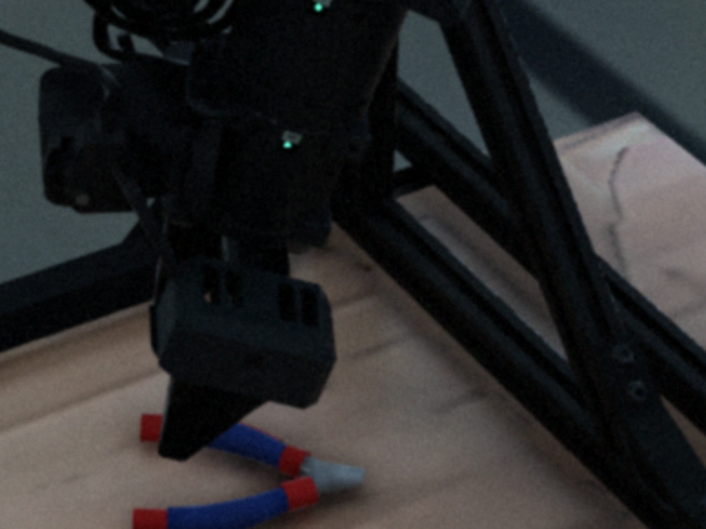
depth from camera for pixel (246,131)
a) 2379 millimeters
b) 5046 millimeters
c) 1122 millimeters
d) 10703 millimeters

c

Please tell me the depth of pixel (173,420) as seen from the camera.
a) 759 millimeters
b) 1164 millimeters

b

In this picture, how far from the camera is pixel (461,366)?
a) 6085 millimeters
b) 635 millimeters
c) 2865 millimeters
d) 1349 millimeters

d

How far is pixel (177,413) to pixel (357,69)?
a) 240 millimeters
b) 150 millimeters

b

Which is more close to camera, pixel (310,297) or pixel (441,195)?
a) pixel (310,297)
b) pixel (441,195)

a

